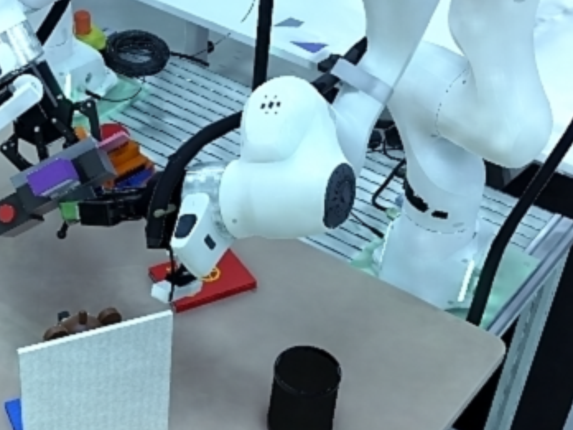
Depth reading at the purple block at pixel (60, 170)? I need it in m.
around 1.25 metres

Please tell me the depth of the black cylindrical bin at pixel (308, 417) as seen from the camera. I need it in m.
around 1.31 metres

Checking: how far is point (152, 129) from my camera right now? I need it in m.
around 2.10 metres

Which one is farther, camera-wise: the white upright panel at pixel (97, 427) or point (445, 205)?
point (445, 205)

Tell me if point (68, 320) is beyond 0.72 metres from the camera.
yep

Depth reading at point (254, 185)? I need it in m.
around 1.19 metres

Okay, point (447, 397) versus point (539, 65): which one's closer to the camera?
point (447, 397)

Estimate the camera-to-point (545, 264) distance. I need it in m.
around 1.88 metres

